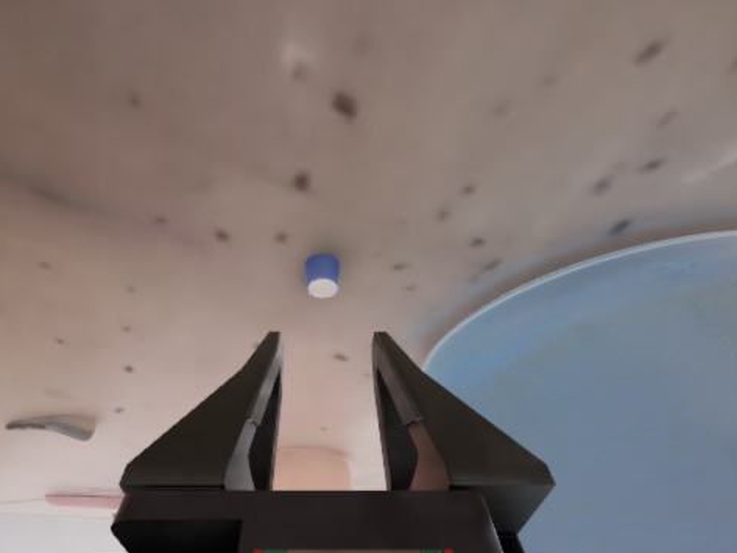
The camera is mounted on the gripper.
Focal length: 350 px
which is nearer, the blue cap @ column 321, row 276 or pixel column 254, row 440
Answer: Pixel column 254, row 440.
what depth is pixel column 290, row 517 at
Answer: Around 61 millimeters.
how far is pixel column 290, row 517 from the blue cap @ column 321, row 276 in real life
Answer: Around 120 millimeters.
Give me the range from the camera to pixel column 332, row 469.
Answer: Around 439 millimeters.
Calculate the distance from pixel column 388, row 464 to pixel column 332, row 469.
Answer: Around 372 millimeters.
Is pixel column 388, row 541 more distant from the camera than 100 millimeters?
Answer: No.
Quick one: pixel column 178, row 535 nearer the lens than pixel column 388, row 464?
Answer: Yes.
